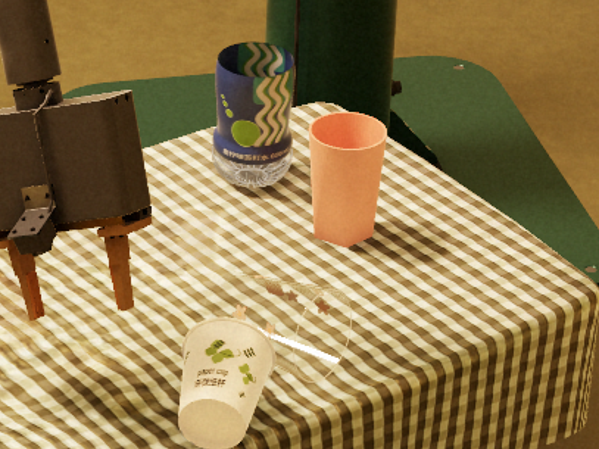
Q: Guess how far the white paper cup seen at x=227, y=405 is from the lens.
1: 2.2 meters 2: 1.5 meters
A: 1
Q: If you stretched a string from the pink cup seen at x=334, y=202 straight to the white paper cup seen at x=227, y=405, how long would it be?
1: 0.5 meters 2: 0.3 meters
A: 2
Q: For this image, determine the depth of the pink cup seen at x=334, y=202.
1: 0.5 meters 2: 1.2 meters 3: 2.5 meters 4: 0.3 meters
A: 3
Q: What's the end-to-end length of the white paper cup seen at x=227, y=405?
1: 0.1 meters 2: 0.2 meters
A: 1
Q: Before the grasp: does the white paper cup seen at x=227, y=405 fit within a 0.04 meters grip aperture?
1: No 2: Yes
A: 1
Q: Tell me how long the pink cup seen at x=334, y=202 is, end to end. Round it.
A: 0.1 meters
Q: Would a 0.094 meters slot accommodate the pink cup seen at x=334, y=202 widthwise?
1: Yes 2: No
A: 1
